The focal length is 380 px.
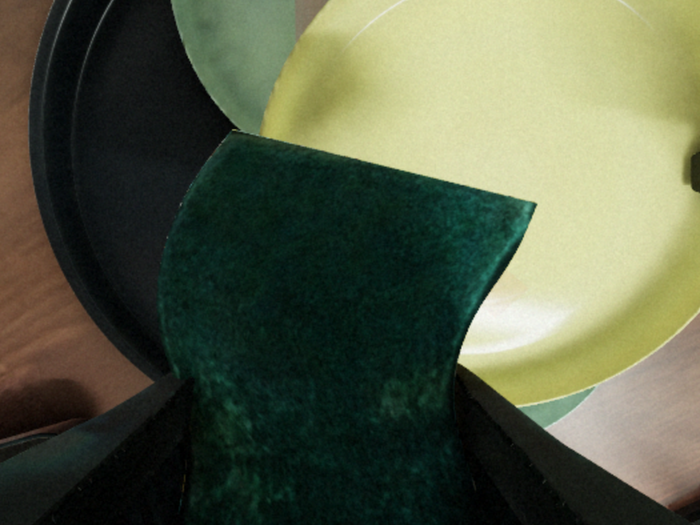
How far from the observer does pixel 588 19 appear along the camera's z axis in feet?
0.467

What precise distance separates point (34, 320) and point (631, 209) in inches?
14.69

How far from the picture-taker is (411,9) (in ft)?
0.466

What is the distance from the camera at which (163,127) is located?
0.235 meters

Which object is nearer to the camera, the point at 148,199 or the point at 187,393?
the point at 187,393

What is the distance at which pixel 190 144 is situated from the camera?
9.38 inches

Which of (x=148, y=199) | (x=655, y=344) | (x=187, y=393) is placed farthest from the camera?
(x=148, y=199)

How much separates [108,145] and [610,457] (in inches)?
17.14

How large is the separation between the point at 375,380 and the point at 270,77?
206mm

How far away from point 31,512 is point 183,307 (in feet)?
0.127

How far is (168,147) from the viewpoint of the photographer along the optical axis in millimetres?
238

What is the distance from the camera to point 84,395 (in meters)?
0.289

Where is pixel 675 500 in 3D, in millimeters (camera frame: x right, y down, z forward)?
(262, 193, 329)

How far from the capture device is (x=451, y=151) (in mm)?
157

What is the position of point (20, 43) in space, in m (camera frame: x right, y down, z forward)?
(-0.205, -0.136, 0.222)

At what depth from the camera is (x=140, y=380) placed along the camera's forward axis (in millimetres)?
287

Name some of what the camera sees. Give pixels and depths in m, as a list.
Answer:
- green sponge (296,393): 0.071 m

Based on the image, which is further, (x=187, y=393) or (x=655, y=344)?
(x=655, y=344)
